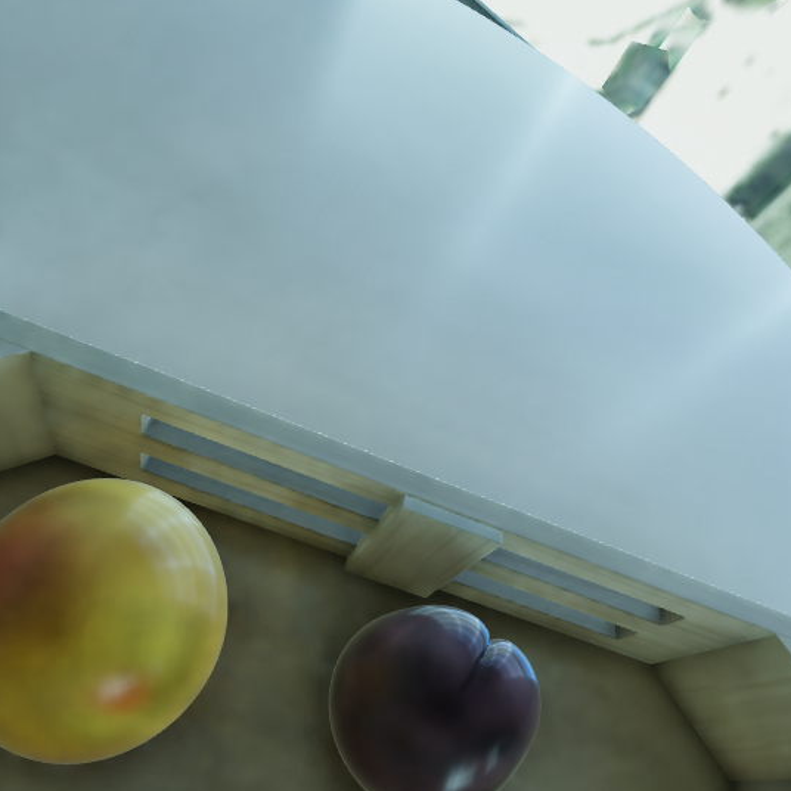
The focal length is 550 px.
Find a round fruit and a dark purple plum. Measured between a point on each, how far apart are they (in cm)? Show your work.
Round fruit: at (87, 644), depth ≈ 9.8 cm
Dark purple plum: at (436, 675), depth ≈ 12.4 cm
Gap across the image ≈ 6.8 cm
Depth gap = 12.4 - 9.8 = 2.6 cm
Total distance = √(gap across the image² + depth gap²) = √(6.8² + 2.6²) = 7.3 cm
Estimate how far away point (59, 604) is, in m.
0.098
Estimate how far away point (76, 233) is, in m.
0.228
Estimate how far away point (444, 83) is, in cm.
41.9
